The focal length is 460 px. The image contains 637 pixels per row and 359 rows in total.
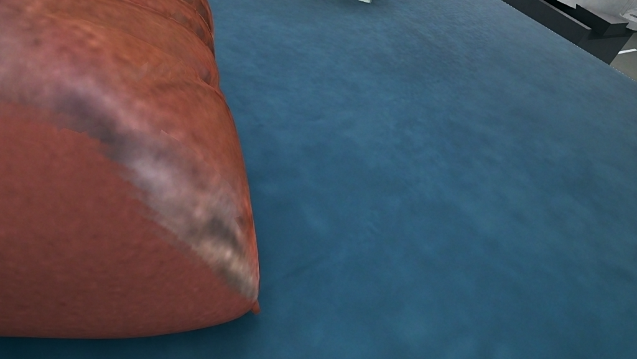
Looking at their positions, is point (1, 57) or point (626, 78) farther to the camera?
point (626, 78)

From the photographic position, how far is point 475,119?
0.309 m

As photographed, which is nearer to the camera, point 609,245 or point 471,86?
point 609,245

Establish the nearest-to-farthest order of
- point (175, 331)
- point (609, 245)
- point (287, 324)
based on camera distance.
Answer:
point (175, 331) → point (287, 324) → point (609, 245)

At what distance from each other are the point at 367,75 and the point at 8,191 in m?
0.250

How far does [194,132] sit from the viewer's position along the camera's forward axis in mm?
117

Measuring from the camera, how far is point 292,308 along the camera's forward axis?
16.9 cm

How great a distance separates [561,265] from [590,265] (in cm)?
1.8

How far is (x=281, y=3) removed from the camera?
36.5cm

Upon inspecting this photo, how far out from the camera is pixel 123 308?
11.8cm

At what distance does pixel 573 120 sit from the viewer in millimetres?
347

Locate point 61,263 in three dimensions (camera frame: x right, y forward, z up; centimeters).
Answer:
(-5.9, 10.5, -1.9)

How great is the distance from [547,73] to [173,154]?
0.386 metres

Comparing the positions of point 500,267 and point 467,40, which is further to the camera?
point 467,40

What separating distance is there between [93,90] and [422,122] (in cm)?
22.2

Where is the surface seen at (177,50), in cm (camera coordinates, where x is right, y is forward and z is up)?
(-4.1, 13.2, 3.7)

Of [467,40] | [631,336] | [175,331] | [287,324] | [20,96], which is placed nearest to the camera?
[20,96]

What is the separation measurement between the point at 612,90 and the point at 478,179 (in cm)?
24.6

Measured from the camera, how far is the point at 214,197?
122mm

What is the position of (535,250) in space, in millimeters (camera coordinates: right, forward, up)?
(108, 227, -35)

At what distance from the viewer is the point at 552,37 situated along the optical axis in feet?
1.576

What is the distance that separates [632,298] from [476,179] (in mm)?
93

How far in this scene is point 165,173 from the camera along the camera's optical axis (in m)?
0.109
